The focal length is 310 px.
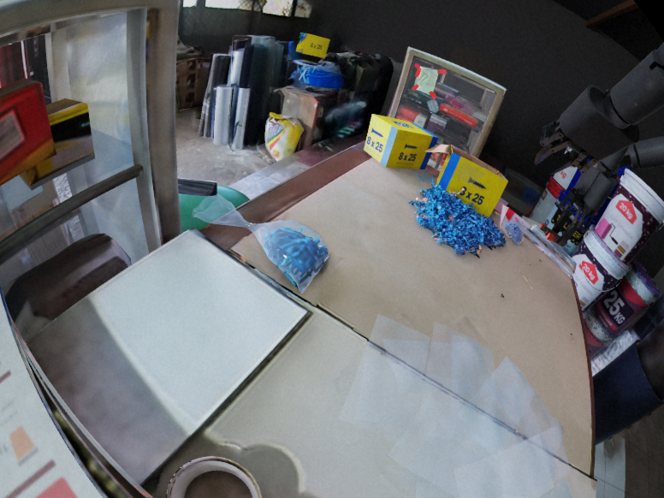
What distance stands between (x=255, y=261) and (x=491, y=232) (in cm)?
49.0

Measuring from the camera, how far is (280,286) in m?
0.345

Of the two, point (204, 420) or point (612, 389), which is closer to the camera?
point (204, 420)

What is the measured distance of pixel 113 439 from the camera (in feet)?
0.529

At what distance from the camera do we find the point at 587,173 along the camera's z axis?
1.723ft

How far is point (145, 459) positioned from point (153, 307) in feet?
0.501

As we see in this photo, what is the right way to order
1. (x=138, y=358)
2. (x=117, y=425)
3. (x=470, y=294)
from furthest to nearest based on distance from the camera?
(x=470, y=294) → (x=138, y=358) → (x=117, y=425)

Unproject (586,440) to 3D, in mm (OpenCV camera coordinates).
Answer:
(388, 255, 274)

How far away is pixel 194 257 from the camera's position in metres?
0.332

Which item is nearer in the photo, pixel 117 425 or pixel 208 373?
pixel 117 425

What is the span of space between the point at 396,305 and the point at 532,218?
6.598ft

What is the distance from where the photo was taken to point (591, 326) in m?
1.307

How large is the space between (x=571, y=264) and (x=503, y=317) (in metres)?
0.412

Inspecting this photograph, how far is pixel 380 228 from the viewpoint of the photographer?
49.1cm

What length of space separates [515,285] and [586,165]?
248 mm

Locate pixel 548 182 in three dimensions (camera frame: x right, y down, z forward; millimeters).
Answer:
(1501, -485, 1719)

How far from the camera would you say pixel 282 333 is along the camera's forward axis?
290 mm

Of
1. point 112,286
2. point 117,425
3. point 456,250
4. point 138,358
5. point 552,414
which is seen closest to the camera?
point 117,425

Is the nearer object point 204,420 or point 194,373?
point 204,420

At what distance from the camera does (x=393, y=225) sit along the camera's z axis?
51.0 centimetres

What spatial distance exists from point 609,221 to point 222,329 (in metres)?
1.682

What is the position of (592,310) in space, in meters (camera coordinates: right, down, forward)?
(1.553, 0.297, 1.324)

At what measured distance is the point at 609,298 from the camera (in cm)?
122.5
